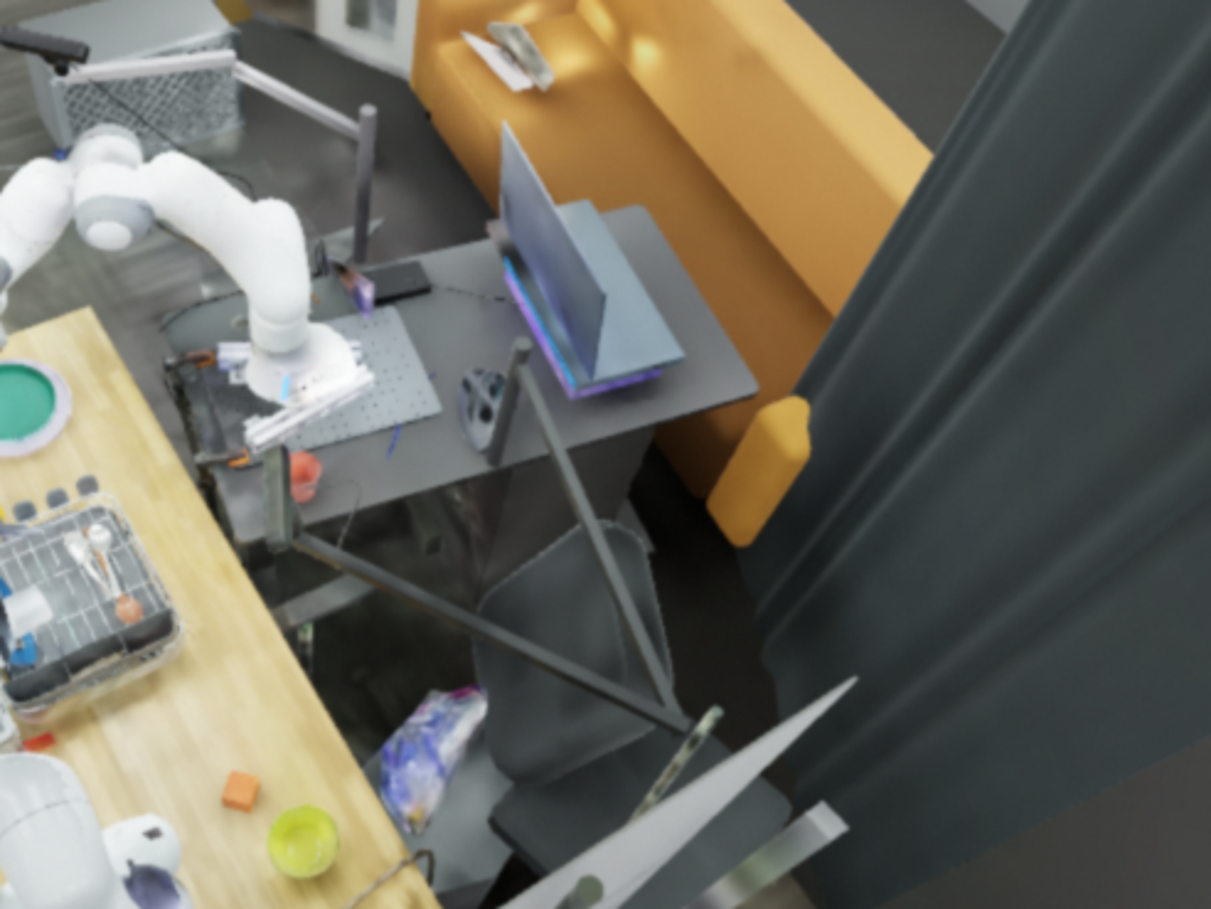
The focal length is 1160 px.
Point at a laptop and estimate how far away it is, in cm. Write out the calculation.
Position in the image: (589, 301)
Edges: (502, 160), (631, 376)
Size in pixels = sqrt((631 - 502)**2 + (376 - 160)**2) = 252 px
Real size ~ 53.2 cm
Depth = focal length * real size / size in pixels = 1160 * 53.2 / 252 = 244.9 cm
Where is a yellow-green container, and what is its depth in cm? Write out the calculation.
Position in the image: (303, 853)
Edges: (265, 842), (339, 842)
Size in pixels = 339 - 265 = 74 px
Real size ~ 12.3 cm
Depth = focal length * real size / size in pixels = 1160 * 12.3 / 74 = 192.8 cm
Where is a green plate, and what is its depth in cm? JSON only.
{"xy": [15, 402], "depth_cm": 238.5}
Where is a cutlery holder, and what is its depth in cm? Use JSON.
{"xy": [47, 681], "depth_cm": 200.5}
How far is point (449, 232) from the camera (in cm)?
377.9
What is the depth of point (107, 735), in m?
2.060
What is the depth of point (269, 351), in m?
2.218
